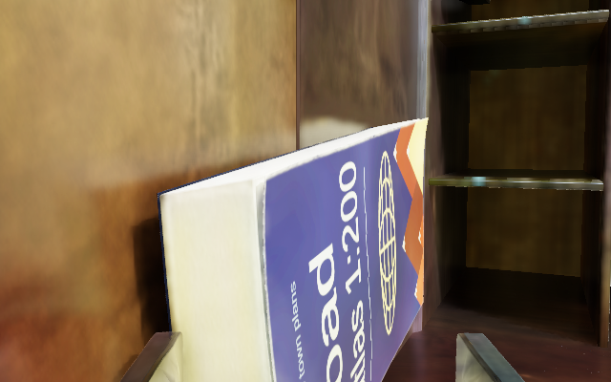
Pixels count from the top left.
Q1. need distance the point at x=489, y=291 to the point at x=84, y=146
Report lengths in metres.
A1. 0.496 m

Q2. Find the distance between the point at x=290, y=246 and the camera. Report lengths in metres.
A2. 0.148 m

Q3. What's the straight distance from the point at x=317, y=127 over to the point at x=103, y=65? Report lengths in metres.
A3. 0.115 m

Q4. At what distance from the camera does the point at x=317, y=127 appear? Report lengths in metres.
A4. 0.242 m

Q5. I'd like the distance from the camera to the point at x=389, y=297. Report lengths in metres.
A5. 0.248 m

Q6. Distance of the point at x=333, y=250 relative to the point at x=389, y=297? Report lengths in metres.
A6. 0.080 m

